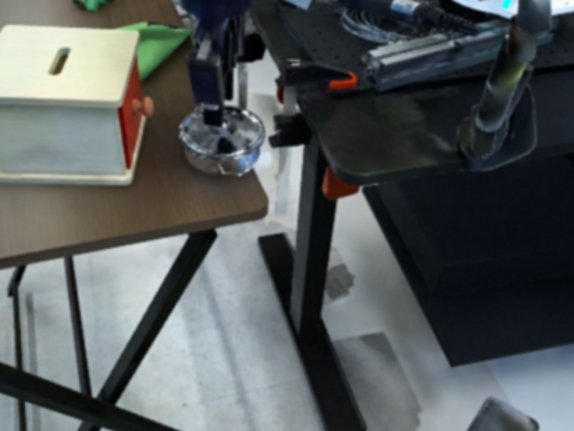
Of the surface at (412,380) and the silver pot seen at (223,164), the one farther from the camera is the surface at (412,380).
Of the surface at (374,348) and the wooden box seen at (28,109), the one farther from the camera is the surface at (374,348).
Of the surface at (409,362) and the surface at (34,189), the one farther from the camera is the surface at (409,362).
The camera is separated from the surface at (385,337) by 1.43 meters.
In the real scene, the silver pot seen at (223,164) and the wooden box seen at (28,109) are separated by 0.21 meters, point to point.
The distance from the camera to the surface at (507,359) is 1.41 meters.
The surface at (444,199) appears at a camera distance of 1.37 meters.
